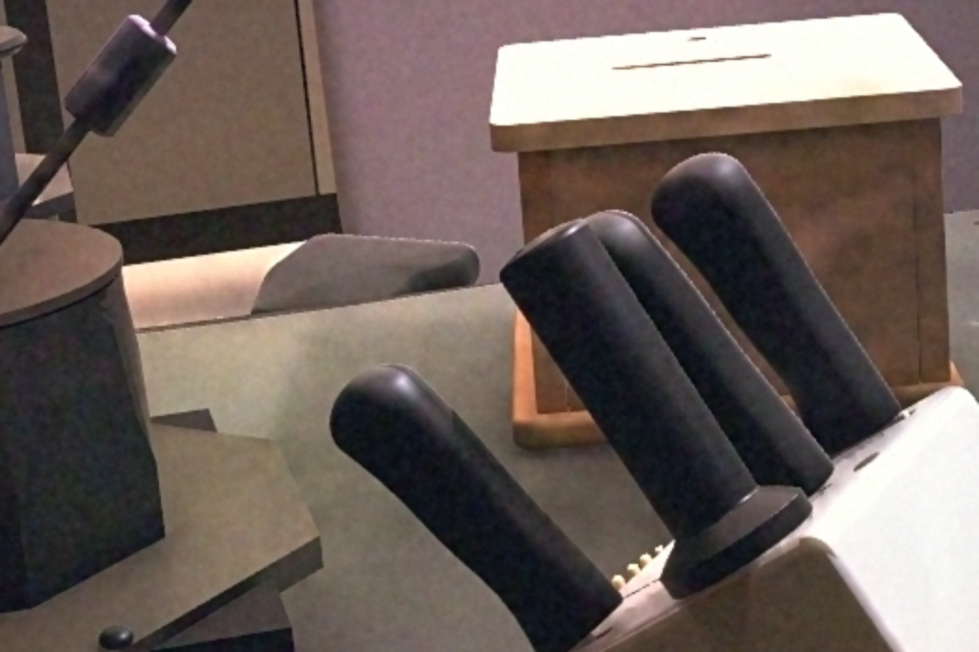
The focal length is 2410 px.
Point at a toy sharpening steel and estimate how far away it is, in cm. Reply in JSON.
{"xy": [665, 456], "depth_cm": 34.9}
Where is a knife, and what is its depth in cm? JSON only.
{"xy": [757, 255], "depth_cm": 39.0}
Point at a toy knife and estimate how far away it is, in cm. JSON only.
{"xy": [562, 611], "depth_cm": 36.4}
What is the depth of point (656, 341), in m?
0.352
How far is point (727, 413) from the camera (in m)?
0.366
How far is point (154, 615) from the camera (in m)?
0.588
